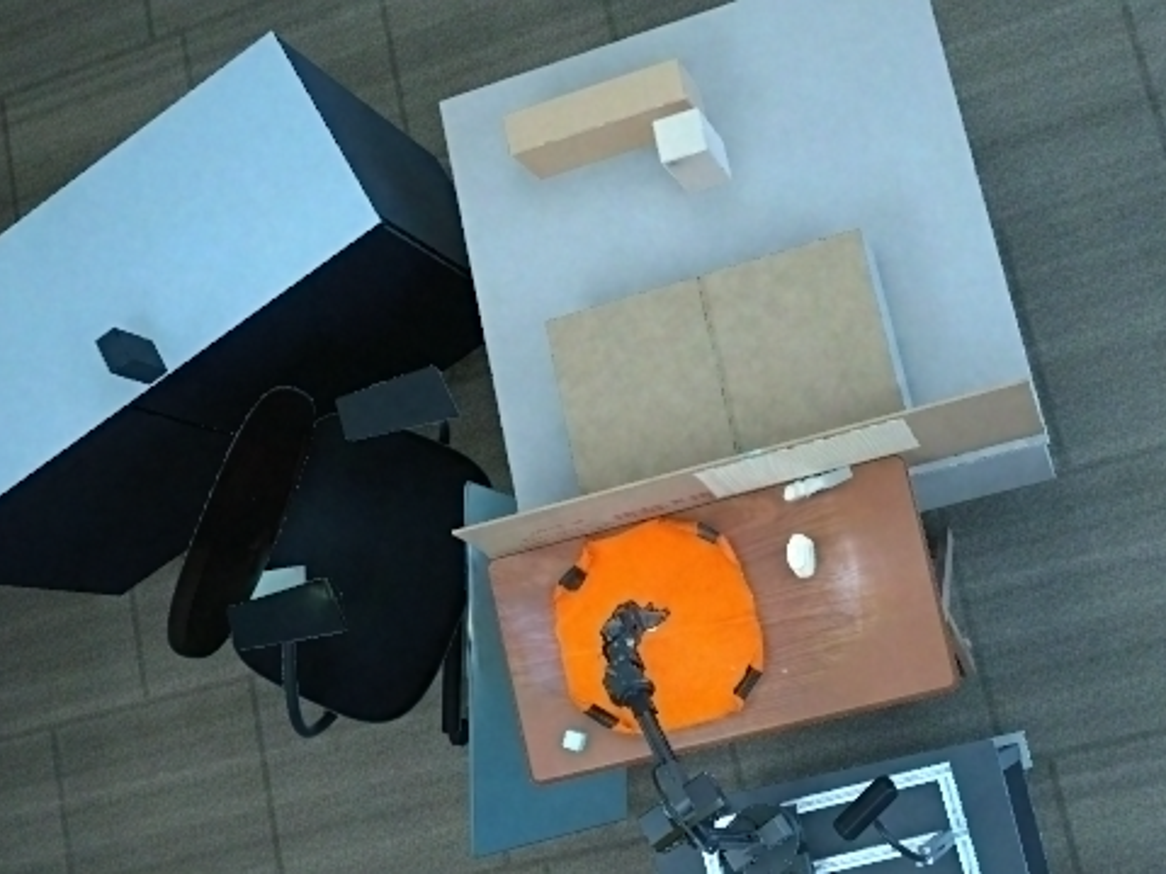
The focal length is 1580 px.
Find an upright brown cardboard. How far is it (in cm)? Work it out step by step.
Position in the image: (603, 508)
Edge pixels: (477, 548), (1037, 405)
Size in the image = sqrt((1037 - 477)^2 + (548 - 405)^2) = 578 px
True size ≈ 84.6 cm
Distance = focal length * true size / size in the image = 1580 * 84.6 / 578 = 231.3 cm
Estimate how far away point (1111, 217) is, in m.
3.003
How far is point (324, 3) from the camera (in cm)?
357.3
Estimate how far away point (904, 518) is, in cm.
226.7
